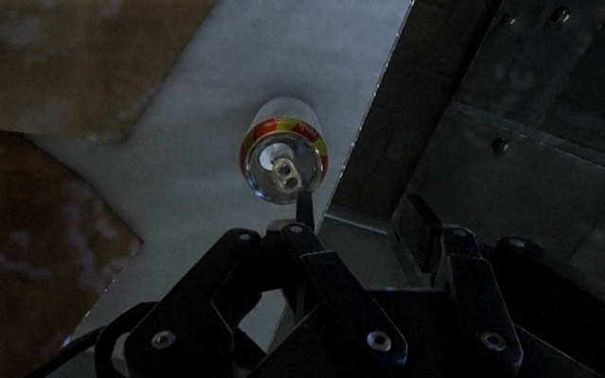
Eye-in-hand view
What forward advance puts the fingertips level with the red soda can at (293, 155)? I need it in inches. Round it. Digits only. 3
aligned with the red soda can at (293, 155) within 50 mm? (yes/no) Yes
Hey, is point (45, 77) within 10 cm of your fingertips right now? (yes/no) No
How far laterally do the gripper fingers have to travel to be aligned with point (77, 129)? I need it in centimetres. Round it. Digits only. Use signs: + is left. 20
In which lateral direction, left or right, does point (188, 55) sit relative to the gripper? left
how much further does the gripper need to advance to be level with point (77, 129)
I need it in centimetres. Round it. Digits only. 10
